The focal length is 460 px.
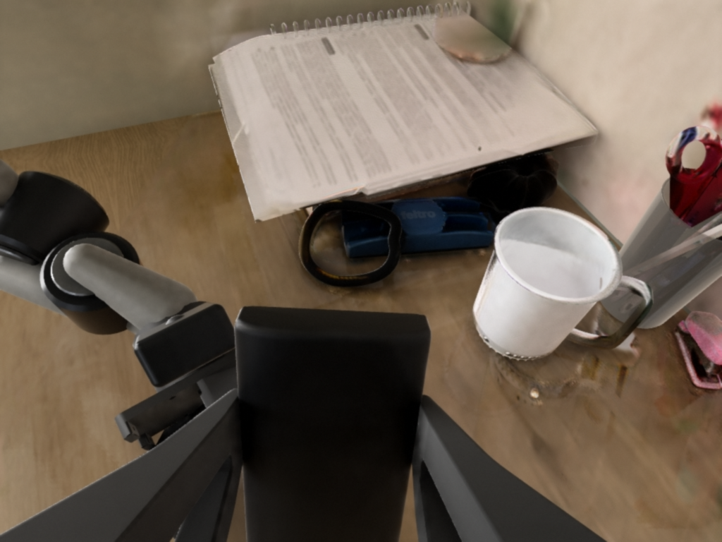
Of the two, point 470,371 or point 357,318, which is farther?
point 470,371

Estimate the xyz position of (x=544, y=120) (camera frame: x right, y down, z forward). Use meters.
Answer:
(0.172, -0.141, 0.433)

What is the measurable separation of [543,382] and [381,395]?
0.306 metres

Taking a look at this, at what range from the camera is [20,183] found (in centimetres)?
30.8

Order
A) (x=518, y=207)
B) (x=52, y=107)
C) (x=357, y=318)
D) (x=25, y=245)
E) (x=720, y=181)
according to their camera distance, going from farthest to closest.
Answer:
(x=52, y=107), (x=518, y=207), (x=720, y=181), (x=25, y=245), (x=357, y=318)

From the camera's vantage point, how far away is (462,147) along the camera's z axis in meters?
0.397

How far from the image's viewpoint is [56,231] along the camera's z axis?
30.4 cm

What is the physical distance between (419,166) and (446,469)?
0.325 m

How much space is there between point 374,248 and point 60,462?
0.931ft

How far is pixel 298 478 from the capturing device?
0.349 feet

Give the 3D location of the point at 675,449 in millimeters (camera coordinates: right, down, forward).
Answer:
(229, 129, 335)

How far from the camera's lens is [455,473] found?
0.239ft

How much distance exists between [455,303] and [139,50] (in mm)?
415

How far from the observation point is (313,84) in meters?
0.435

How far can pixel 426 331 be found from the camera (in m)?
0.094

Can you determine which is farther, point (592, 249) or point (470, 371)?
point (470, 371)

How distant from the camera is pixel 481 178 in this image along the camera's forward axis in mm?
462
